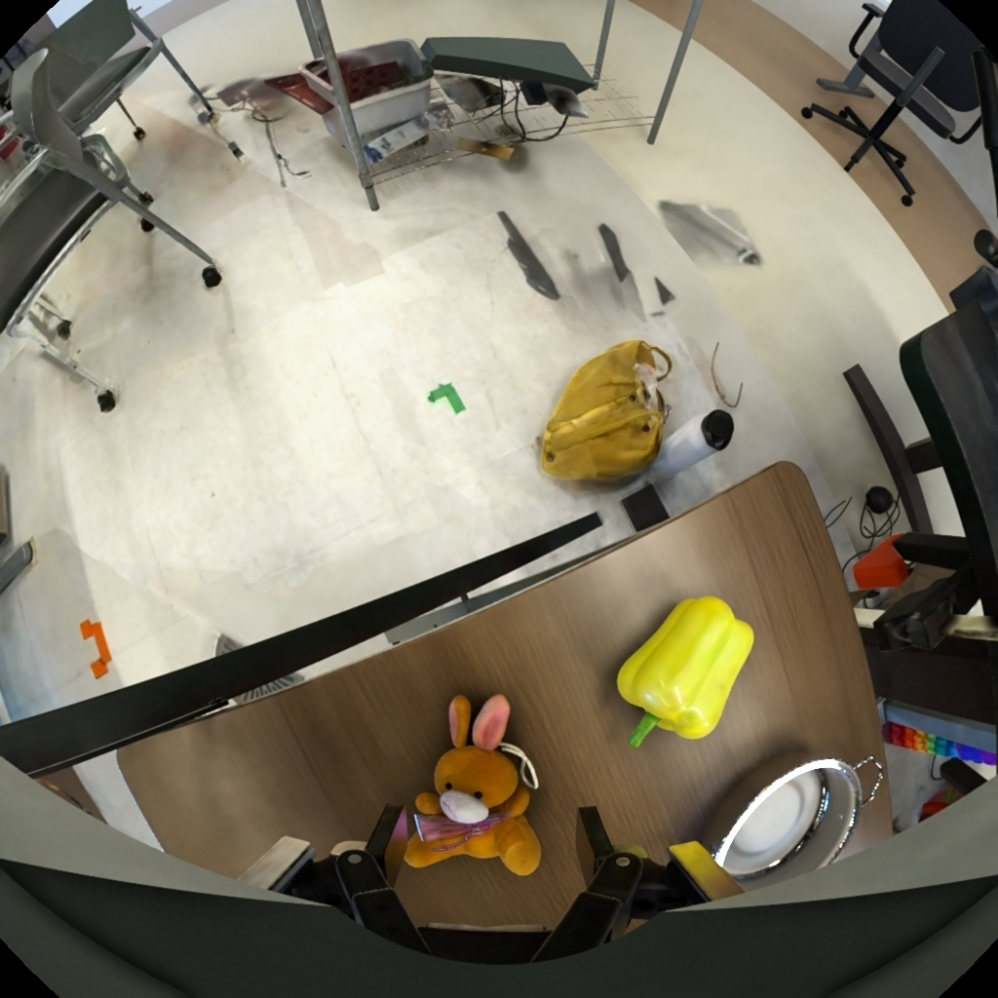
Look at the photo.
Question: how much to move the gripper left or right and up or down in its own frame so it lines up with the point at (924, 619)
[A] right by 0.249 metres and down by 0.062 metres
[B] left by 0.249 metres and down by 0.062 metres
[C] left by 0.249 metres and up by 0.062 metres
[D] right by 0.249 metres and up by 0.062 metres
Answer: D

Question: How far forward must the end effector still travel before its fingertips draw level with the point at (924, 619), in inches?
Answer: 0.6 inches

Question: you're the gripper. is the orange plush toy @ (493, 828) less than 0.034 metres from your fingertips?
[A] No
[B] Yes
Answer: B

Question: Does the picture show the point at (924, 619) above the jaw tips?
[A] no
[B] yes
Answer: B

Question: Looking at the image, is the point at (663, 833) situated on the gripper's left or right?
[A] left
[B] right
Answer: B

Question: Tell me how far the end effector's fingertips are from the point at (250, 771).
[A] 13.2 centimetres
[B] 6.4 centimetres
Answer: A

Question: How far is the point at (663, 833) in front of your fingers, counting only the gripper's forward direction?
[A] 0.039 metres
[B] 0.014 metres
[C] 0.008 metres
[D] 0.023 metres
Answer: A

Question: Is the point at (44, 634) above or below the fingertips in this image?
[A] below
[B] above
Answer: B

